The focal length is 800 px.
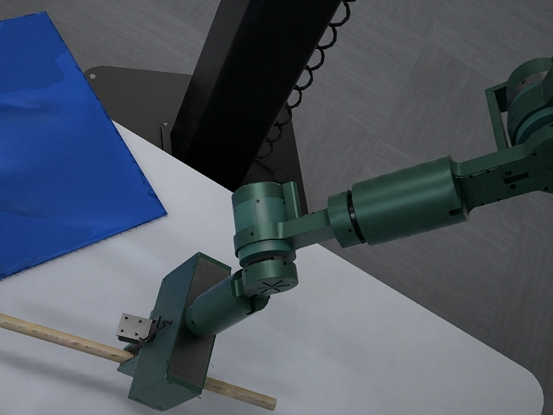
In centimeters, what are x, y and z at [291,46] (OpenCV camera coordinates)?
(2.4, -25.8, 128.7)

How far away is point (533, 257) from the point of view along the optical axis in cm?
236.2

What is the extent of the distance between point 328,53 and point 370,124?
0.913 ft

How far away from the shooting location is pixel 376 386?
1.127 metres

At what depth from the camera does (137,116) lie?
5.526ft

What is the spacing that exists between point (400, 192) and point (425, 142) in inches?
71.51

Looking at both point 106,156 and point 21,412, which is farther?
point 106,156

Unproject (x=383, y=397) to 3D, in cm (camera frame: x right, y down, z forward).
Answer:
(15.0, 26.6, 112.2)

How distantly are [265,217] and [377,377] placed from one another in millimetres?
486

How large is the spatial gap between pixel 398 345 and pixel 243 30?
0.533 m

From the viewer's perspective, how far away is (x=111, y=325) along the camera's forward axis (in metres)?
1.046

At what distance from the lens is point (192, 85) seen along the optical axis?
1515mm

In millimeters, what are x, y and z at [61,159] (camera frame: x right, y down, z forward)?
(-307, -68, 1141)

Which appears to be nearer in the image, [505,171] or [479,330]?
[505,171]

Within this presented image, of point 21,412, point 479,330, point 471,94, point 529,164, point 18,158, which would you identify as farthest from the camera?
point 471,94

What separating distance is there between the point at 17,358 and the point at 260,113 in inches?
25.26

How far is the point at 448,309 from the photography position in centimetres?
216.5

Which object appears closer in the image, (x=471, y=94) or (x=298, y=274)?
(x=298, y=274)

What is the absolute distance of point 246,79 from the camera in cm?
134.5

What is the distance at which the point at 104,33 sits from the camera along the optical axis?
2260 millimetres

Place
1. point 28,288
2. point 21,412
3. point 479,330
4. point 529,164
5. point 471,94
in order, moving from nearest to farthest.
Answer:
1. point 529,164
2. point 21,412
3. point 28,288
4. point 479,330
5. point 471,94

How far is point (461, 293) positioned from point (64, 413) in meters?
1.456

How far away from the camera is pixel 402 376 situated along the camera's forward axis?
1.149m
